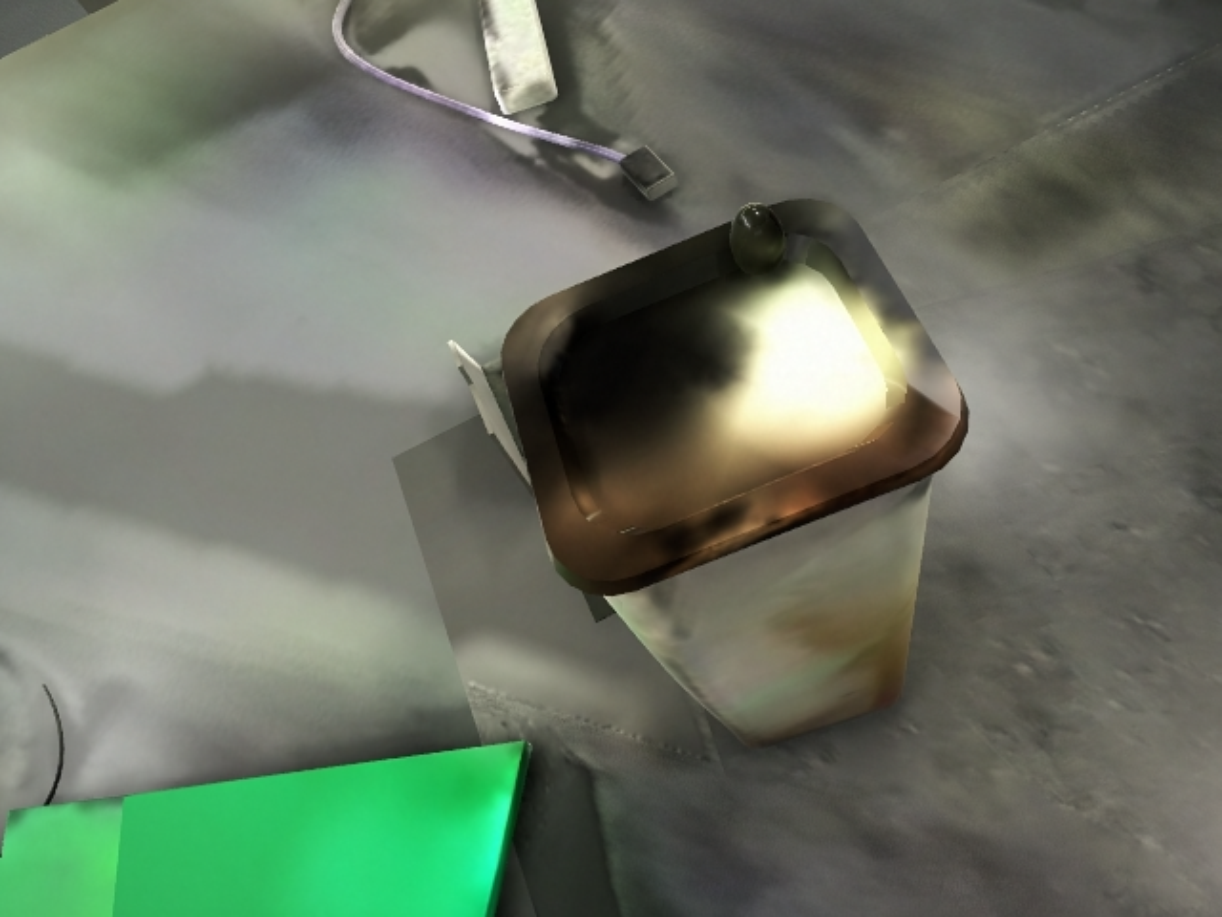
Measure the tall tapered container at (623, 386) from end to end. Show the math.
Physical span ≈ 12.7 cm
Edges: (525, 462), (913, 311)
Span in pixels = √((913 - 525)² + (462 - 311)²) = 416 px
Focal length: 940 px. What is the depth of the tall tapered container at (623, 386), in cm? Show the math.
Distance = focal length · physical span / span in pixels = 940 · 12.7 / 416 = 28.7 cm
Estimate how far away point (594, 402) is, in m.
0.307
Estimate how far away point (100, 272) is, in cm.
88.1
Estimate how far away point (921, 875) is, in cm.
46.7
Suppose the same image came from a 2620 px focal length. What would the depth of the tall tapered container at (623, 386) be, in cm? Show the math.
Distance = focal length · physical span / span in pixels = 2620 · 12.7 / 416 = 80.0 cm
